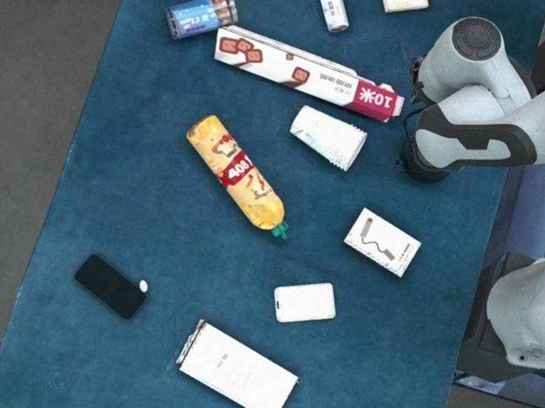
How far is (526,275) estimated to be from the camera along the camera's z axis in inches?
80.49

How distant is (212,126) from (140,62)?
0.596ft

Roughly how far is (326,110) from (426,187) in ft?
0.702

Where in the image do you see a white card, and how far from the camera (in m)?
[316, 297], 2.131 m

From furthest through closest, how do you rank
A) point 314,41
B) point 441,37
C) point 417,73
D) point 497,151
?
point 314,41
point 417,73
point 441,37
point 497,151

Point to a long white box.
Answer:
[270,61]

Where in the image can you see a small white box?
(389, 242)

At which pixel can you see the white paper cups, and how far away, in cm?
[323, 141], 213.5 cm

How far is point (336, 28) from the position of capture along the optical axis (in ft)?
7.345

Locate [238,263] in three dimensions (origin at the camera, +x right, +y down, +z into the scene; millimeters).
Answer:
(-55, 97, 2132)

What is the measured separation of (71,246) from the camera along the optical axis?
2105 millimetres

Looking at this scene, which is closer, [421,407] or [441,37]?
[441,37]

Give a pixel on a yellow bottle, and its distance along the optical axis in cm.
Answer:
[225,164], 210.7 cm

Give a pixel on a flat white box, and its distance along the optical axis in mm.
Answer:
(256, 389), 2070 mm

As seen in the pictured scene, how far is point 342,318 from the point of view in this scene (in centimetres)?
213.2

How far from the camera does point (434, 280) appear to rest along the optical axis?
2.165m

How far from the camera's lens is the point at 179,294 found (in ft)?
6.919

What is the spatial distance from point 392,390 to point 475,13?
2.235 ft

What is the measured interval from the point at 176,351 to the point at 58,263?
0.779 ft

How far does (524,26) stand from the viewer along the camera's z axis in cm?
228.8

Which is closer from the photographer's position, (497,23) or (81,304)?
(81,304)

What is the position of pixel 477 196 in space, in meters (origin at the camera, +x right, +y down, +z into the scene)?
(0.349, -0.013, 2.207)

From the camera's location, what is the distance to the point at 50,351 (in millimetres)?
2064
